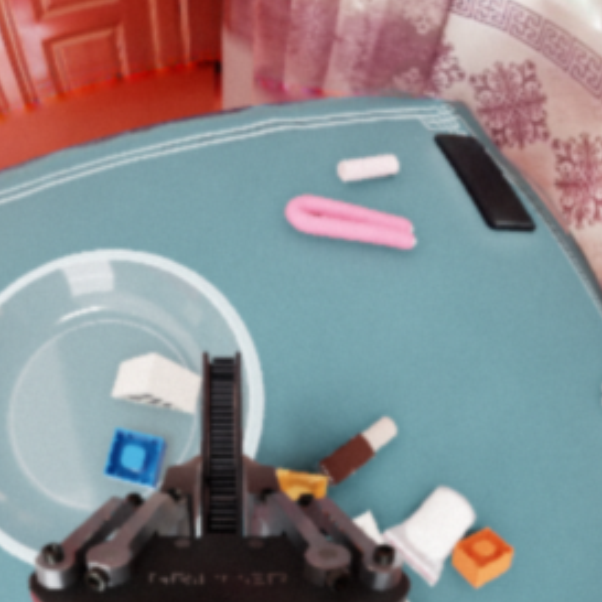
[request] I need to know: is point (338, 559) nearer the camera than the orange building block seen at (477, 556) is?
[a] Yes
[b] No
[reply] a
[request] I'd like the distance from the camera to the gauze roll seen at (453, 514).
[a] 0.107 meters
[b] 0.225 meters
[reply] b
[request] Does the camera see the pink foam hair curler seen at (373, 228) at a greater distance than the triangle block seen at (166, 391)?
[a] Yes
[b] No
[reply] a
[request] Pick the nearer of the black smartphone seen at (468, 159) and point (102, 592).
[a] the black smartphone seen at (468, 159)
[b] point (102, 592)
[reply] b
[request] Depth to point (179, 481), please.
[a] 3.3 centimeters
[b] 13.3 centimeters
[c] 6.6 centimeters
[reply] b
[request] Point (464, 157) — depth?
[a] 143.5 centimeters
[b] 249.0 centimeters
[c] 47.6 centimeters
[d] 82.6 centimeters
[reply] c
